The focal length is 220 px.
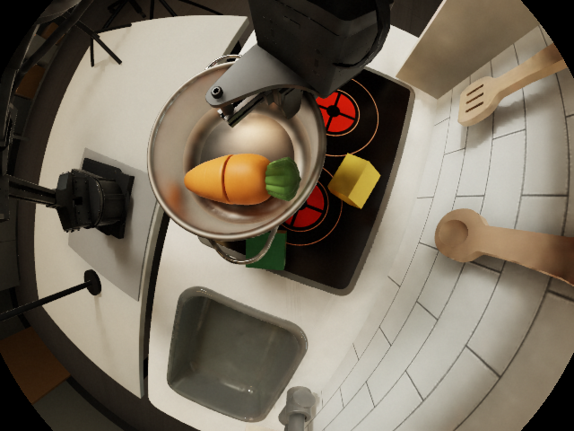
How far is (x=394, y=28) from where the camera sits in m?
0.215

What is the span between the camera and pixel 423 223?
0.196 metres

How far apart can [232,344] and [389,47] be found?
51.2 cm

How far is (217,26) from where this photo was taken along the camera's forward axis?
351 mm

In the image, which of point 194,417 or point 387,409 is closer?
point 387,409

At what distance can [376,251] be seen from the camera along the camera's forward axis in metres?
0.233

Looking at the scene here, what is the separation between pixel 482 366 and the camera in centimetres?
6.4

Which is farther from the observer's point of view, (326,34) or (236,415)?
(236,415)

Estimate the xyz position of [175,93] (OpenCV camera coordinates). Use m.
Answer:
(-0.079, -0.086, 0.125)

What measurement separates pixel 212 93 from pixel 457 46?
0.754 ft

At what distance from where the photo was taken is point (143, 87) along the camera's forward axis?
1.205ft

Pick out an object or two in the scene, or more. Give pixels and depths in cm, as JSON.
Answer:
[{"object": "yellow block", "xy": [351, 172], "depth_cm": 19.5}, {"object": "wooden spoon", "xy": [457, 240], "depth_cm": 11.8}, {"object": "faucet", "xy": [297, 400], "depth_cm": 21.3}, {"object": "wooden slotted spatula", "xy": [477, 100], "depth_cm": 10.9}, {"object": "orange carrot", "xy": [212, 181], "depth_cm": 14.2}]

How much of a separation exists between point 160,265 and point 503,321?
1.111ft

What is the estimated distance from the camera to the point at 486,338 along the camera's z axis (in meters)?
0.073

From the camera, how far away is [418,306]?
0.154 m

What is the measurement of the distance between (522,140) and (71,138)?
868 millimetres

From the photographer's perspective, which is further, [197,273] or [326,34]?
[197,273]

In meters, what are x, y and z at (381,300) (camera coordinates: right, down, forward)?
(0.109, 0.098, 0.223)
